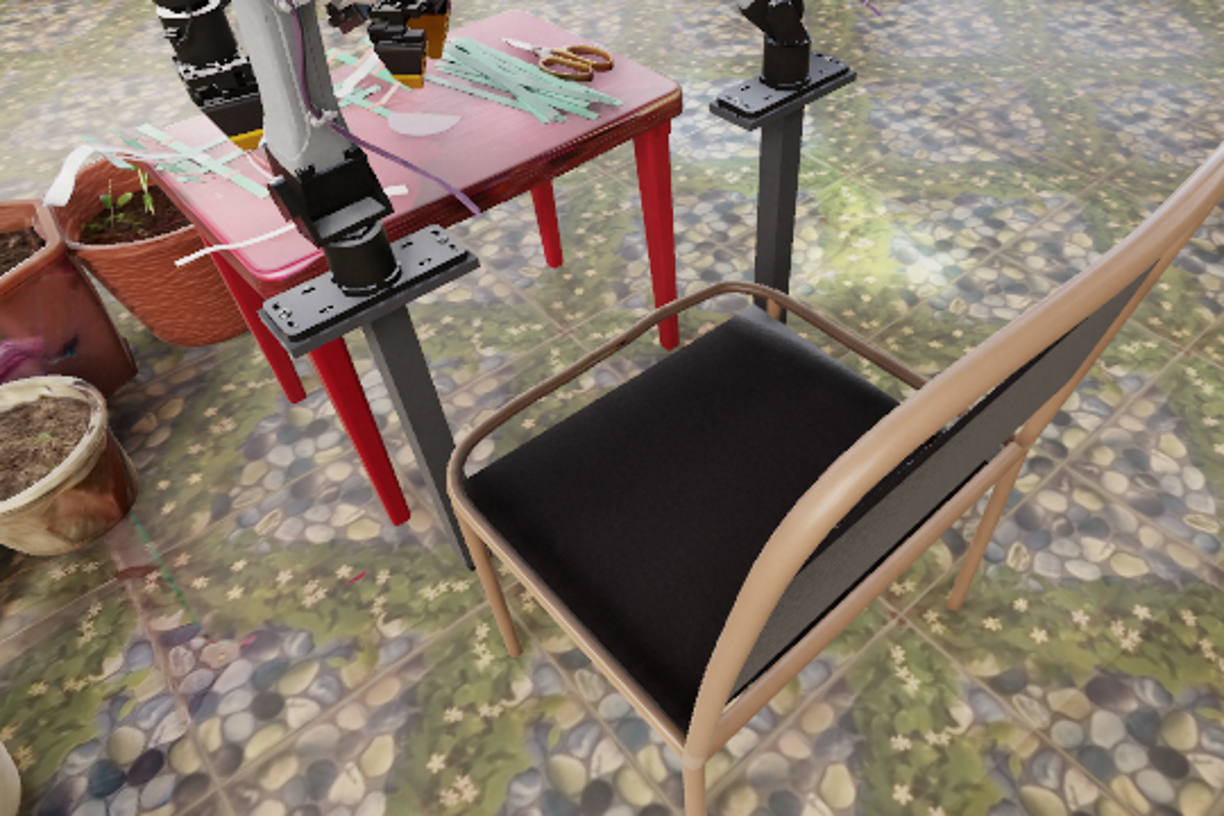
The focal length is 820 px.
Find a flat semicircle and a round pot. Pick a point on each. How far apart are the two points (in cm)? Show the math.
Flat semicircle: at (425, 121), depth ≈ 110.7 cm
Round pot: at (66, 495), depth ≈ 117.0 cm
Gap in the image plane ≈ 73.5 cm
Depth gap = 117.0 - 110.7 = 6.3 cm
Distance = sqrt(gap in the image plane^2 + depth gap^2) = sqrt(73.5^2 + 6.3^2) = 73.8 cm
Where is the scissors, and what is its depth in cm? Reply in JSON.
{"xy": [567, 53], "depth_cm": 121.8}
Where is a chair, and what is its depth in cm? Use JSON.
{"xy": [762, 465], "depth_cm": 92.6}
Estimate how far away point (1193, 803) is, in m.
0.961
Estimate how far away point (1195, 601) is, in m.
1.139
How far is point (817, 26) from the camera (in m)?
2.493
